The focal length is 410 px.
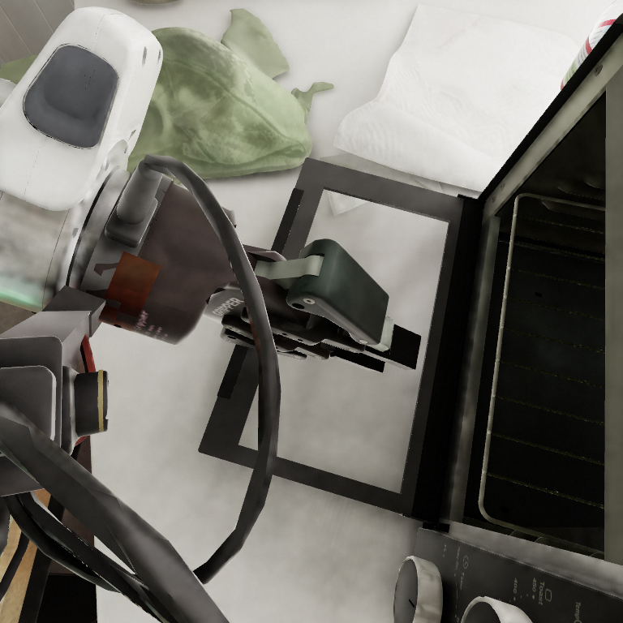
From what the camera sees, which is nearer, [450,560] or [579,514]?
[450,560]

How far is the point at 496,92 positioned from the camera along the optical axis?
1.554 ft

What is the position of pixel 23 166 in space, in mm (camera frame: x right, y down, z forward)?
(-98, -49, 141)

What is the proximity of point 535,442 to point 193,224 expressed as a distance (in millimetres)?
289

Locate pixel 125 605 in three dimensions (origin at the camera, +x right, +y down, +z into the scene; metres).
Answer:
(-0.132, 0.209, 0.293)

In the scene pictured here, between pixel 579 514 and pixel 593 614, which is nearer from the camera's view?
pixel 593 614

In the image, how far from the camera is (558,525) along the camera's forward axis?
0.942 ft

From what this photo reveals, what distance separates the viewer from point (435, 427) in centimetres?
30.7

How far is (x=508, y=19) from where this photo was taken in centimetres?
54.0

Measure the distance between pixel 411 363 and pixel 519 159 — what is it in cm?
21.3

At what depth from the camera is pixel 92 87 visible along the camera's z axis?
0.14m

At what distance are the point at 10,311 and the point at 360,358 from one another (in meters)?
1.32

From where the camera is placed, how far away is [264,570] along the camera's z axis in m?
0.30

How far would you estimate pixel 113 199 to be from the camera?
0.17 m

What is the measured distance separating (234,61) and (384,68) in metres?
0.19

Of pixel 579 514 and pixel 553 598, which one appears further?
pixel 579 514

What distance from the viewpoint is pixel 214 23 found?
54.9cm

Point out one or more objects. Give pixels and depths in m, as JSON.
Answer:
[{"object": "oven wire rack", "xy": [489, 423], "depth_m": 0.256}]
